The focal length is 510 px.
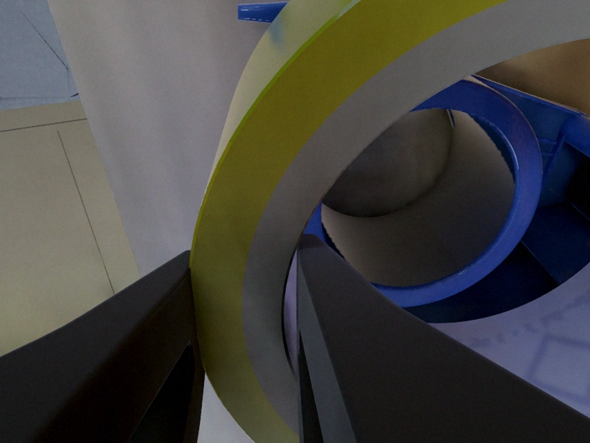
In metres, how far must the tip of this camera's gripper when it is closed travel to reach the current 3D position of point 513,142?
0.093

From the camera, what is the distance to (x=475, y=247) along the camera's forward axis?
0.534 ft

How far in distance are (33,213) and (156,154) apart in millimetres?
946

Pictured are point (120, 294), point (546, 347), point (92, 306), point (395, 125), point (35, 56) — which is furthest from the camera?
point (92, 306)

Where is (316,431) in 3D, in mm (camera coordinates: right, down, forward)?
(3, 26, 63)

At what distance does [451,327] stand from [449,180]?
7.8 cm

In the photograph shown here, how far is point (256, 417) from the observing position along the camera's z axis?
0.083m

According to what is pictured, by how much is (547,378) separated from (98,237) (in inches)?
41.11

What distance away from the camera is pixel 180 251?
0.203m

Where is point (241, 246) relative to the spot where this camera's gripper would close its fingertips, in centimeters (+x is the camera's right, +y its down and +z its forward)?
(0.0, -0.6, -1.7)

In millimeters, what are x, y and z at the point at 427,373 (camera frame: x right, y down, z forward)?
(8, 9, 32)

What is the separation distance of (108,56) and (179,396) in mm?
129

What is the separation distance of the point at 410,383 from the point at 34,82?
28.55 inches

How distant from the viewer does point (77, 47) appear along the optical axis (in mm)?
160

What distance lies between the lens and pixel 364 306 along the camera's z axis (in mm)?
44

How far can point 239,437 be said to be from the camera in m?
0.264

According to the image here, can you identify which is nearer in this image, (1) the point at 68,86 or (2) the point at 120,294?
(2) the point at 120,294

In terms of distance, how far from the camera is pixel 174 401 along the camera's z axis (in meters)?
0.068

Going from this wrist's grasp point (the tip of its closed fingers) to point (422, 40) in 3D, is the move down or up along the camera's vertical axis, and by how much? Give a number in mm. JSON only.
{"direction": "up", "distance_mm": 27}

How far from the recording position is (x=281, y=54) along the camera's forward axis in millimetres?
60

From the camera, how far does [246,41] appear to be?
0.165m

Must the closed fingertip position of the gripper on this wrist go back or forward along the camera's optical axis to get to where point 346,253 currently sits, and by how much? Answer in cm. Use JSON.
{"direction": "forward", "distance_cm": 8.5}

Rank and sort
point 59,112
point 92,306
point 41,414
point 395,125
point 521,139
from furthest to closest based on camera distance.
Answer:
point 92,306 > point 59,112 > point 395,125 > point 521,139 > point 41,414

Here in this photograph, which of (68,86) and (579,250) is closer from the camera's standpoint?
(579,250)

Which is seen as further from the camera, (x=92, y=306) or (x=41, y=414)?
(x=92, y=306)

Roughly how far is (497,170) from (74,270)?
107.1 cm

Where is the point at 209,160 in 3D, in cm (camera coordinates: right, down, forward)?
(-3.1, -2.2, 18.5)
